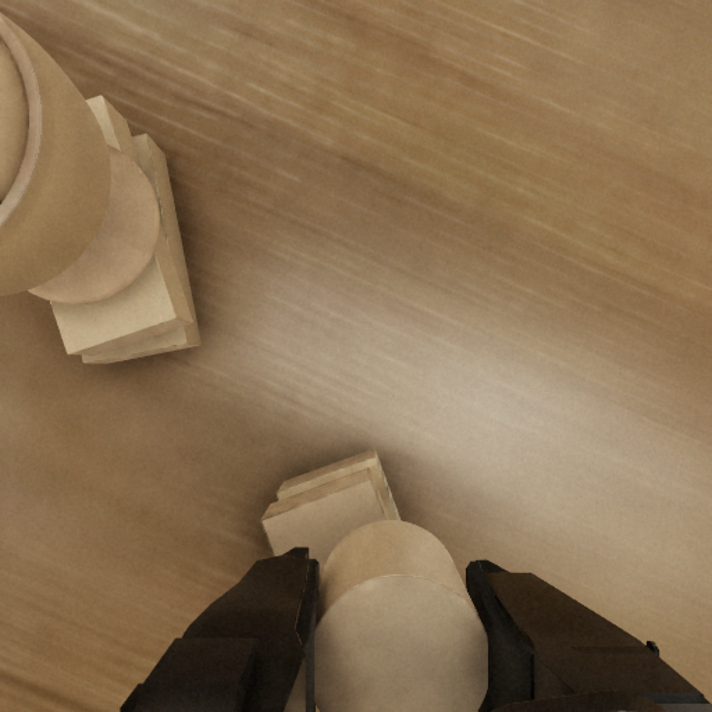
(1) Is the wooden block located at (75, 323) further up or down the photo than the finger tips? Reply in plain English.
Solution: In the photo, the wooden block located at (75, 323) appears further up.
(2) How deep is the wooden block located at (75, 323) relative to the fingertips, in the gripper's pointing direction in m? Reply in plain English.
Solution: It's 0.030 meters.
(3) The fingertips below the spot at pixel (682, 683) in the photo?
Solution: No.
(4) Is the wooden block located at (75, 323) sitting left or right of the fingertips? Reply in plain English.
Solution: The wooden block located at (75, 323)? left.
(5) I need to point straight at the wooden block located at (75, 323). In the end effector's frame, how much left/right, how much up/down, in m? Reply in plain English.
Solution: It's 0.078 meters to the left and 0.059 meters up in the gripper's frame.
